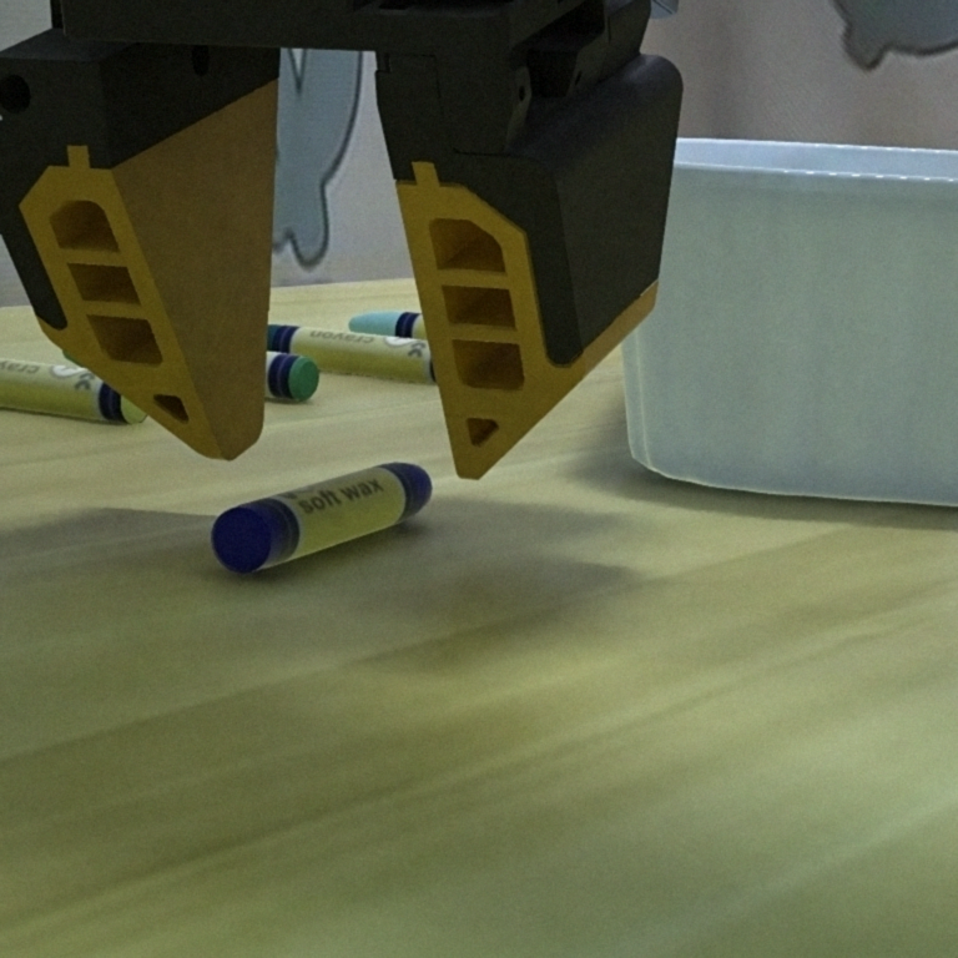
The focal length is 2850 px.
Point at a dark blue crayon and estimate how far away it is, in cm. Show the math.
Position in the image: (318, 523)
Edge pixels: (311, 484), (332, 546)
Apparent size = √((332 - 311)² + (546 - 484)²) = 65 px
Actual size ≈ 1.0 cm
Depth = focal length · actual size / apparent size = 2850 · 1.0 / 65 = 43.8 cm
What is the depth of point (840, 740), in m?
0.34
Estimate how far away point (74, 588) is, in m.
0.41
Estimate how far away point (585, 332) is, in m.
0.43
